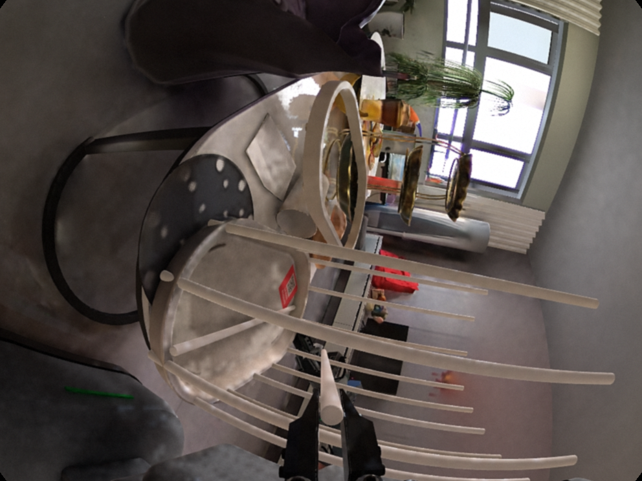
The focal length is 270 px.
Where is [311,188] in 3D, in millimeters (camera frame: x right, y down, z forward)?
(-12, -69, 357)

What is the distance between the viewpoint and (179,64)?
0.432 m

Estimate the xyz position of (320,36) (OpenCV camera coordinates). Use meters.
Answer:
(-0.001, -0.292, 0.315)

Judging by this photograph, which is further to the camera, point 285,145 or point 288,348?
point 288,348

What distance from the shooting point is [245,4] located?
11.22 inches

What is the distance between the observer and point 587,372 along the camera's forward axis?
119 mm

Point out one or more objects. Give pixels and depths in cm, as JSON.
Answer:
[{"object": "dish", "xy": [464, 181], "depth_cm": 58.7}, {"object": "white rod", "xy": [331, 407], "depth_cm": 9.8}, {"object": "black dotted round disc", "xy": [179, 193], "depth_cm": 23.3}]

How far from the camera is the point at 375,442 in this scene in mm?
82

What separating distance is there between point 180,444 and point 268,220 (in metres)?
0.556

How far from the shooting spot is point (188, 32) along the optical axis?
35.3 cm

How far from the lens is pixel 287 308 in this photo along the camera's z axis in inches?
21.75

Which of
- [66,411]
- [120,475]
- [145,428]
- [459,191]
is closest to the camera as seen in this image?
[66,411]

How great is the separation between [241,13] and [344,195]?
0.455 m

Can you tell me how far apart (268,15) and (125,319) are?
2.330 ft

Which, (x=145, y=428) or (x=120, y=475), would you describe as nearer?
(x=120, y=475)

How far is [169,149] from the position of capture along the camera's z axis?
307mm

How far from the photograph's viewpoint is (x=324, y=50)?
0.330 metres

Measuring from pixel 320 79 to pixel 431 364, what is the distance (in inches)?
21.82
